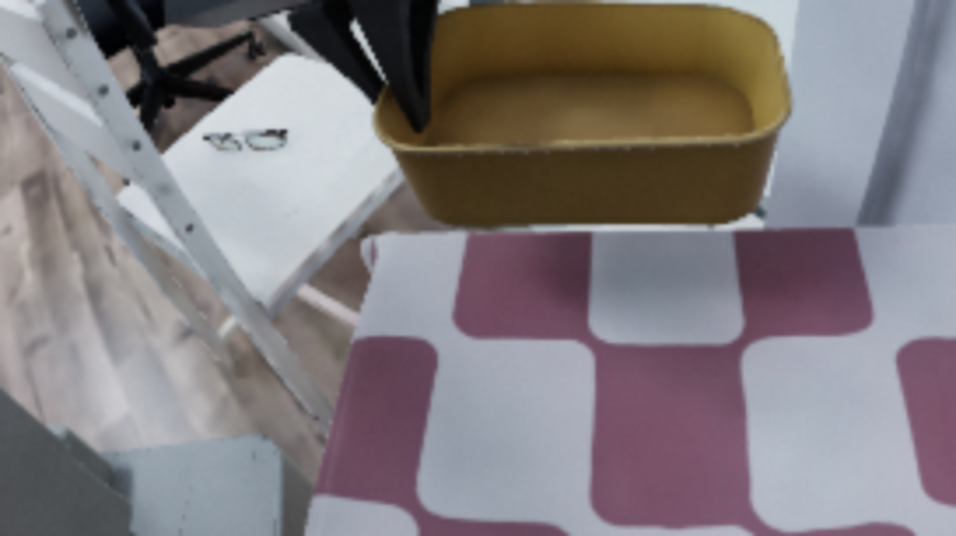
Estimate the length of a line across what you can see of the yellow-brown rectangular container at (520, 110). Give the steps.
Physical size ≈ 17.2 cm
Edge pixels: (371, 113), (790, 113)
Apparent size = 790 − 371 = 419 px
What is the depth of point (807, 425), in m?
0.286
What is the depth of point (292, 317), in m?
1.330
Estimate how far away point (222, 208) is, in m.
0.918
